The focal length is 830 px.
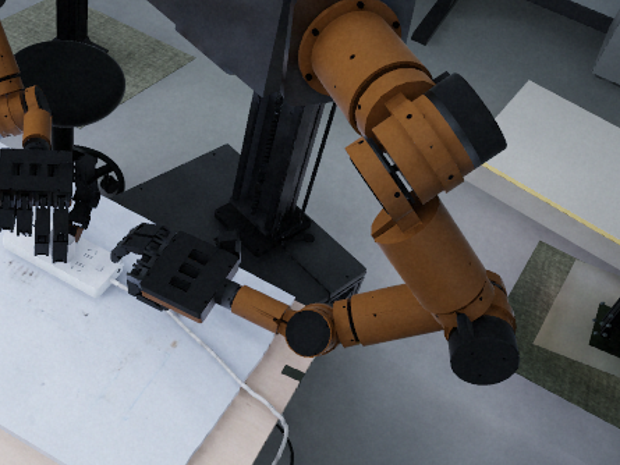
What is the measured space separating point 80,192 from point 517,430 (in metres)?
1.418

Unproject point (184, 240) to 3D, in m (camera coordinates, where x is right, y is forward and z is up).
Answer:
(-0.212, 1.399, -0.013)

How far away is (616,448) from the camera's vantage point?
234.3cm

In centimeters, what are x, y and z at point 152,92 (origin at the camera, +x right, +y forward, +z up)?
(-56.2, 294.2, 50.0)

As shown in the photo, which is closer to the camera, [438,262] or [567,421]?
[438,262]

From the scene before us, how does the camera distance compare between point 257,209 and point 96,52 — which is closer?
point 257,209

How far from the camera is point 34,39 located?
299.5cm

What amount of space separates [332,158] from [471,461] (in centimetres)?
116.0

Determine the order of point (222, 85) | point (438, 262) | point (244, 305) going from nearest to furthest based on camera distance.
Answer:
point (438, 262)
point (244, 305)
point (222, 85)

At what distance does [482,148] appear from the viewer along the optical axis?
105.9cm

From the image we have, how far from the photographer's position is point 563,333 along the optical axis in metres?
2.580

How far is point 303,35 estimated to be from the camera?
1.234 m

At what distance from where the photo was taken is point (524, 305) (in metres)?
2.626

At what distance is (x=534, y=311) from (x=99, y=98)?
146.7 cm

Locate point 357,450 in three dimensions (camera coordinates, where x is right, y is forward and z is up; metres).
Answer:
(0.122, 2.165, -0.563)

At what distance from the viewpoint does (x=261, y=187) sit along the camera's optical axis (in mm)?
1991

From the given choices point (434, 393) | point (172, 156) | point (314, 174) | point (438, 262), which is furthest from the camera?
point (172, 156)

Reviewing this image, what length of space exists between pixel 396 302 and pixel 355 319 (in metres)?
0.069

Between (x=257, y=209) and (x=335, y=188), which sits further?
(x=335, y=188)

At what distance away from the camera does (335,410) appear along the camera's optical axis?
87.84 inches

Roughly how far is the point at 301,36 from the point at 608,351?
68.43 inches

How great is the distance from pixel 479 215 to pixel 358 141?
185.3cm

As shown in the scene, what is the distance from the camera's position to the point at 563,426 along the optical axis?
235.5 cm
